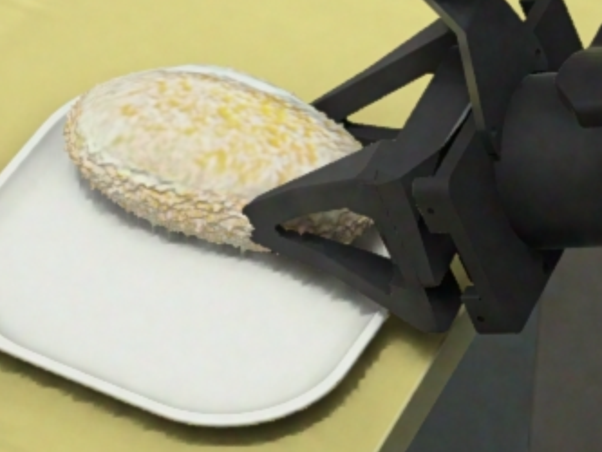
Along the camera's viewing axis, point (517, 55) is 114.2 centimetres out.
Point (290, 346) sits 118.2 centimetres from the camera.
From where the picture was taken, point (317, 386) is about 115.6 centimetres away.
The camera sees the bun @ (165, 120) at a depth of 119.8 centimetres.
